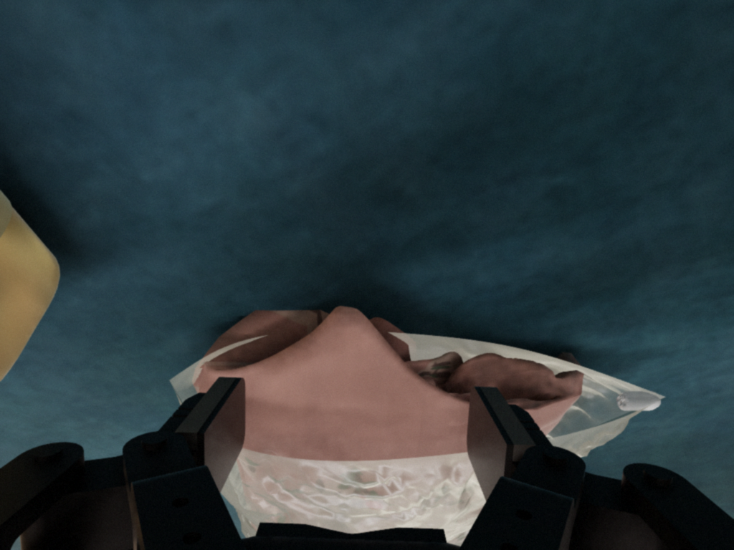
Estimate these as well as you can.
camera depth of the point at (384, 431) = 176 mm
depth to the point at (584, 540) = 100 mm
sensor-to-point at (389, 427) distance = 176 mm
